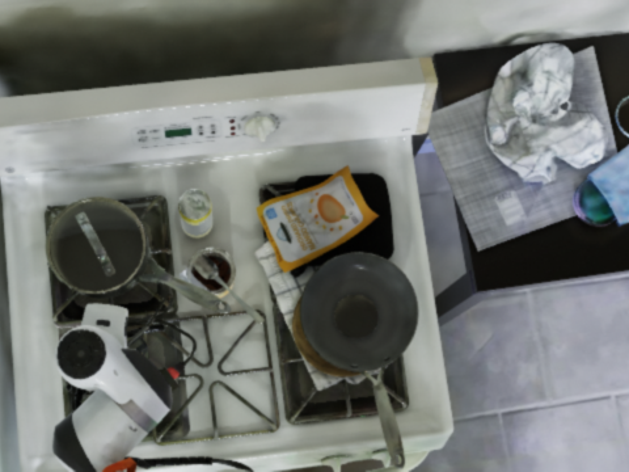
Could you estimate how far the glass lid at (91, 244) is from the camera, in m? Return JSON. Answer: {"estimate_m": 1.79}
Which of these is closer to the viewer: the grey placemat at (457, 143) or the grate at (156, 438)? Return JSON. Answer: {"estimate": "grate"}
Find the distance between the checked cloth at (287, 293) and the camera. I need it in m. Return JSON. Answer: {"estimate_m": 1.92}
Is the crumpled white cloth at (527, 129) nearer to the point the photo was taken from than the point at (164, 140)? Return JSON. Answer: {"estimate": false}
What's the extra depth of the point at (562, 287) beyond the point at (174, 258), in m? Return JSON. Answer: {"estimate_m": 0.98}
